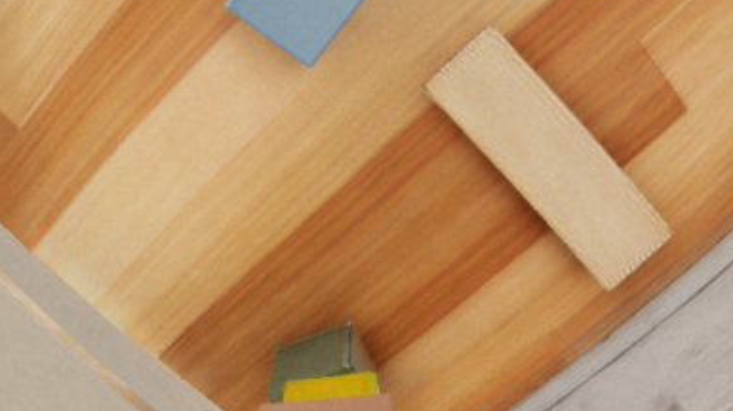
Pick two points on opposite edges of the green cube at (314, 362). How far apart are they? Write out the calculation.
Real size ≈ 3.3 cm
Edge pixels: (272, 366), (369, 357)
Size in the image = √((369 − 272)² + (366 − 357)²) = 97 px
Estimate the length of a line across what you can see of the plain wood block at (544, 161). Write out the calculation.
Real size ≈ 2.9 cm
Edge pixels: (516, 188), (584, 126)
Size in the image = √((584 − 516)² + (188 − 126)²) = 92 px
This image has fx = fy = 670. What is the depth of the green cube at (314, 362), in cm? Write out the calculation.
Depth = focal length × real size / size in the image = 670 × 3.3 / 97 = 22.8 cm
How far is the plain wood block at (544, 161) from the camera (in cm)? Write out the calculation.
Depth = focal length × real size / size in the image = 670 × 2.9 / 92 = 21.1 cm
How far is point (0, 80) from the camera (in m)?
0.201
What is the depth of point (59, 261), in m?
0.226
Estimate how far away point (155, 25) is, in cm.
19.6
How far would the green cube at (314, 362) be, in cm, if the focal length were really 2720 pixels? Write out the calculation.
Depth = focal length × real size / size in the image = 2720 × 3.3 / 97 = 92.5 cm
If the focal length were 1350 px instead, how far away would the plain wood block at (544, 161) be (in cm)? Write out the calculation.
Depth = focal length × real size / size in the image = 1350 × 2.9 / 92 = 42.6 cm
